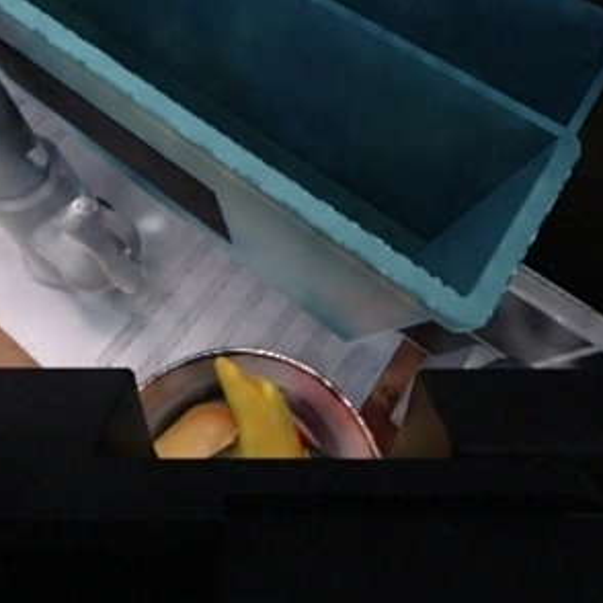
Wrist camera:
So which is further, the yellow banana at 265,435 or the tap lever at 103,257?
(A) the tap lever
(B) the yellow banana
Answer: A
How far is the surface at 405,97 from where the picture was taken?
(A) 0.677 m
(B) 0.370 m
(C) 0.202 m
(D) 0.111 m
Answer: D
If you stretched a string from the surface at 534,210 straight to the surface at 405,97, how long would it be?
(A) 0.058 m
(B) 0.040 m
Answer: B
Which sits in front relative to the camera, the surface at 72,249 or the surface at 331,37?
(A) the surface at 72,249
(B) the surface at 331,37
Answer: B
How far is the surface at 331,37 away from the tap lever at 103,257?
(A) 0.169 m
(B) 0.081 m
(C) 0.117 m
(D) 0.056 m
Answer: C
